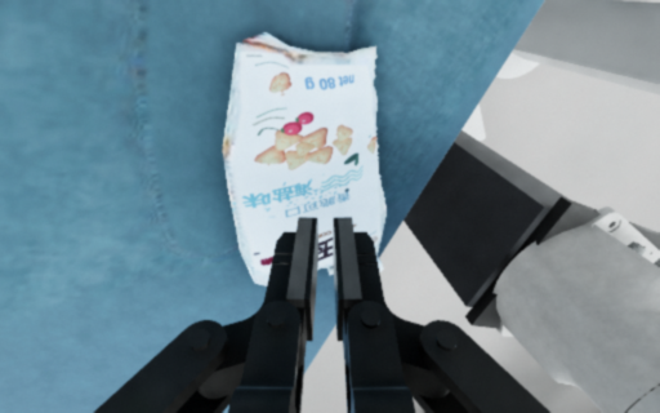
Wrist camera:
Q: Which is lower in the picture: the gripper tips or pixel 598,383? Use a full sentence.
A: Pixel 598,383 is lower in the picture.
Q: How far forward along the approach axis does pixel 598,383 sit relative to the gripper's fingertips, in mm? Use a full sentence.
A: For the fingertips to be even with pixel 598,383, the arm must advance 41 millimeters.
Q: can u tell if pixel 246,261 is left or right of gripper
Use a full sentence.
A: The lateral correction needed for pixel 246,261 is to the left.
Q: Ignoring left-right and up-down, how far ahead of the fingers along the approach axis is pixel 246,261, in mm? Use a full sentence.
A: The approach-axis offset between the TCP and pixel 246,261 is 91 millimeters.
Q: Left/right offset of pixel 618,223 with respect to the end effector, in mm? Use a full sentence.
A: In the left-right direction, pixel 618,223 is displaced from the claw by 301 millimeters right.
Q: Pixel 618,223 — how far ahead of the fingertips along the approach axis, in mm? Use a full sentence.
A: To be level with pixel 618,223, the gripper must still advance 179 millimeters.
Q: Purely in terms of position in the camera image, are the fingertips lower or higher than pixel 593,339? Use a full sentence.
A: The fingertips are higher in the camera image.
